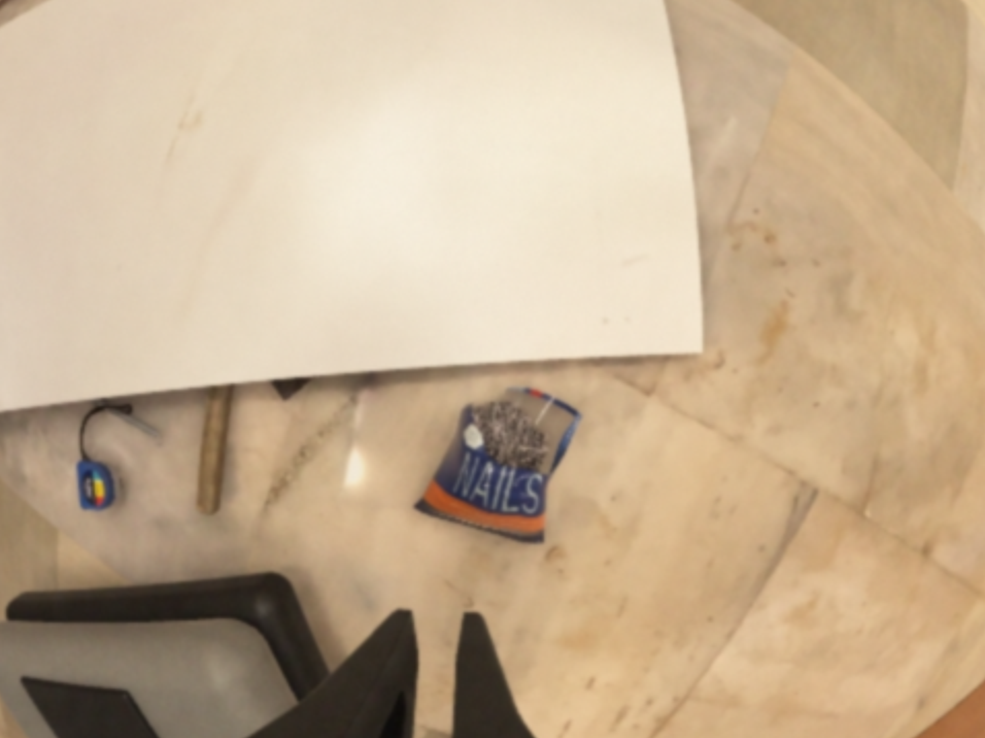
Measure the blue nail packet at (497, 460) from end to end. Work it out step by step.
Real size: about 14.4 cm
Edge pixels: (477, 529), (520, 387)
Size in pixels = sqrt((520 - 477)^2 + (529 - 387)^2) = 148 px
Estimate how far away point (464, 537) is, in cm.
50.2
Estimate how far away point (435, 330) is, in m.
0.414
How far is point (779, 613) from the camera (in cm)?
54.3
